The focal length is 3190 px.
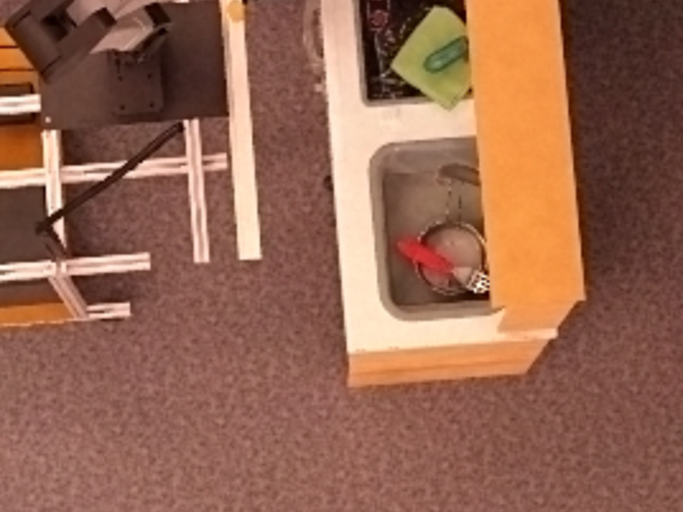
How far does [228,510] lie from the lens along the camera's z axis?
491.7 centimetres

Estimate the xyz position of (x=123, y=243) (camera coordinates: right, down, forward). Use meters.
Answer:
(-0.339, -0.020, 4.969)

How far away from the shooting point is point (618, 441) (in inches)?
194.37

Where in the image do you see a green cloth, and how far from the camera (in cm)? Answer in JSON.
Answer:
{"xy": [434, 29], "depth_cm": 435.5}

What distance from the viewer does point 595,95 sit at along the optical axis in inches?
197.09

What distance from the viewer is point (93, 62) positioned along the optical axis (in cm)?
434.8

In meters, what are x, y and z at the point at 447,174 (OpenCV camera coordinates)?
(0.138, -0.106, 4.183)

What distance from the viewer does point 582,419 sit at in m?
4.941

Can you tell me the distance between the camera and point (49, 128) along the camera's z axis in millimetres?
4337

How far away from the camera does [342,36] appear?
436.3 cm

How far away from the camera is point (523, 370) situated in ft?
16.085
